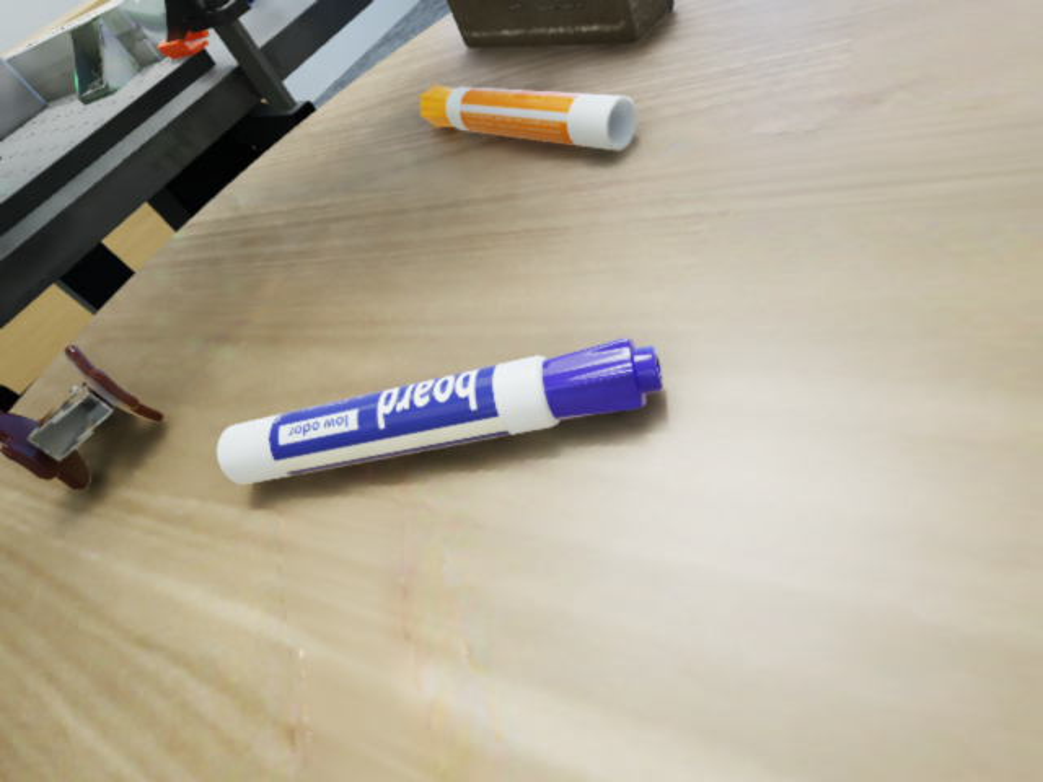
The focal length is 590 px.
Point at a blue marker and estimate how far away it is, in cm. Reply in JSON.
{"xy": [465, 404], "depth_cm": 13.9}
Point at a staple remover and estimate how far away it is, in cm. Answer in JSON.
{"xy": [64, 424], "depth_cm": 20.7}
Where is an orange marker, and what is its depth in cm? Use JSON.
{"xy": [620, 126], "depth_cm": 21.5}
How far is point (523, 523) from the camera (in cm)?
13.2
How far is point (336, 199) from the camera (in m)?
0.278
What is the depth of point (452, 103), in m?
0.258
